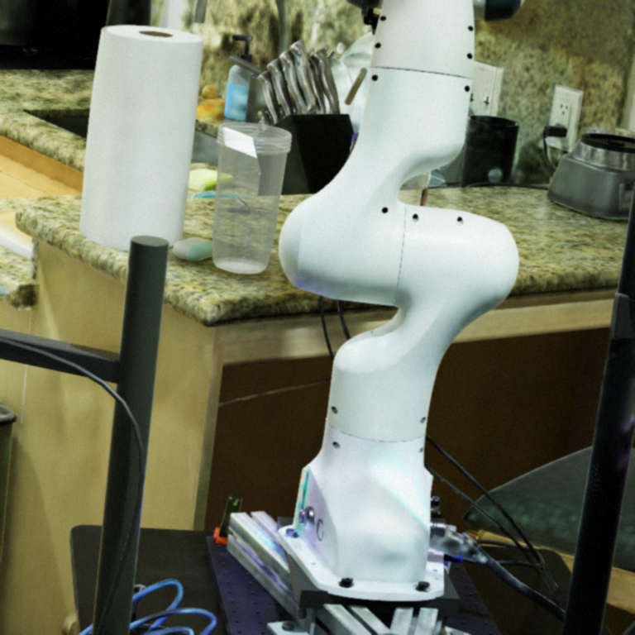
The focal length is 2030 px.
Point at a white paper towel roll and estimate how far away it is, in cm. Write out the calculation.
Position in the image: (122, 174)
Edges: (87, 132), (193, 144)
Size in pixels = √((193 − 87)² + (144 − 132)²) = 107 px
Real size ≈ 14.6 cm
Distance = focal length × real size / size in pixels = 2030 × 14.6 / 107 = 277.0 cm
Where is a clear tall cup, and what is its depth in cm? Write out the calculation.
Position in the image: (245, 150)
Edges: (232, 271), (256, 124)
Size in pixels = √((256 − 232)² + (271 − 124)²) = 149 px
Real size ≈ 20.5 cm
Distance = focal length × real size / size in pixels = 2030 × 20.5 / 149 = 279.3 cm
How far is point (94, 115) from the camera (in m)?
2.794
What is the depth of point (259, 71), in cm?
429.8
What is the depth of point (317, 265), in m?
2.131
